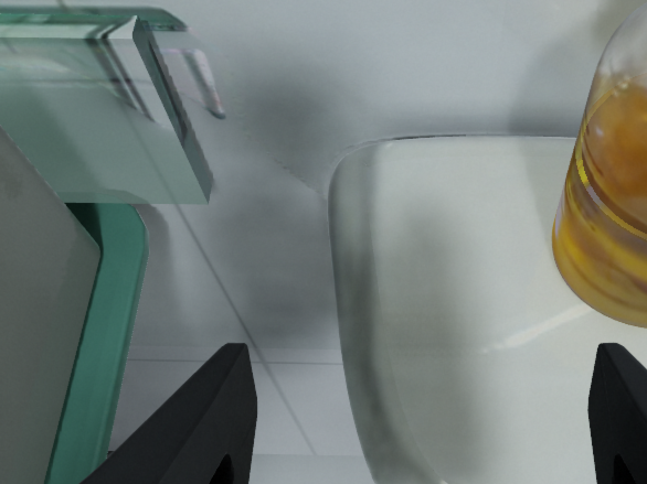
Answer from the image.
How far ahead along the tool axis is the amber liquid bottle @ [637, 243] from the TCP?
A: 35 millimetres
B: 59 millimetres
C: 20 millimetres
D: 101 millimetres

D

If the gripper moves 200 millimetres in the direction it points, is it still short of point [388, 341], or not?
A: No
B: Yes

A

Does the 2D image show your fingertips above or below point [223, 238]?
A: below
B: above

A

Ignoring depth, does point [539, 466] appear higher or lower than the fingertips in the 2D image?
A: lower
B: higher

A

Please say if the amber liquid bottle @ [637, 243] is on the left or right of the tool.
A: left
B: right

B

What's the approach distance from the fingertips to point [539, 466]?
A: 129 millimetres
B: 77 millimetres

B

